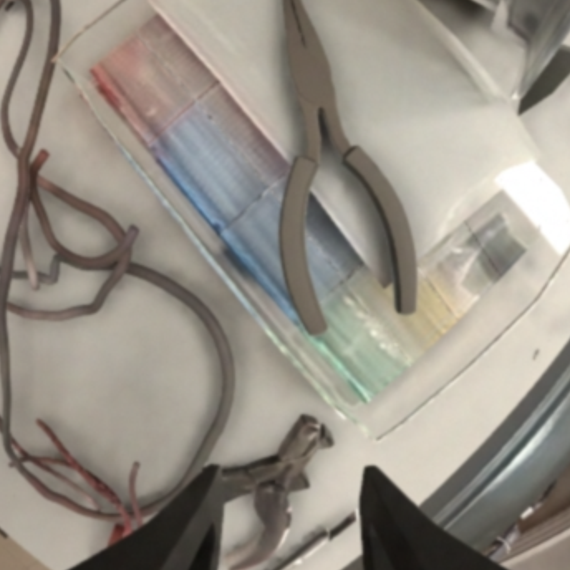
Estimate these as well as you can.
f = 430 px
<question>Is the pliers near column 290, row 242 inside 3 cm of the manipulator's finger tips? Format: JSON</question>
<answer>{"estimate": false}</answer>
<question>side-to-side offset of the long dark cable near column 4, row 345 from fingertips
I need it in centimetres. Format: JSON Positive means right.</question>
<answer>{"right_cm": -13.0}</answer>
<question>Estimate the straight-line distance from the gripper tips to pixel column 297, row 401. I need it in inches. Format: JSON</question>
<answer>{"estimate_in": 3.9}</answer>
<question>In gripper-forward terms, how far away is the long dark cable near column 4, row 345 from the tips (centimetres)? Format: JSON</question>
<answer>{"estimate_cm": 6.5}</answer>
